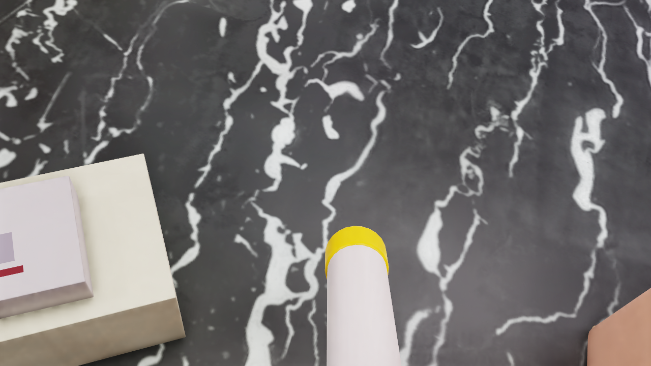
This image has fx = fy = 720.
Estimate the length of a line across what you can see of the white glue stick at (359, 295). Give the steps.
True span ~ 1.2 cm
Opposite edges: (327, 296), (390, 295)
Span in pixels = sqrt((390 - 327)**2 + (296 - 295)**2) = 63 px
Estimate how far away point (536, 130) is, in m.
0.313
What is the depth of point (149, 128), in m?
0.293
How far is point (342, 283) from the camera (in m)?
0.136
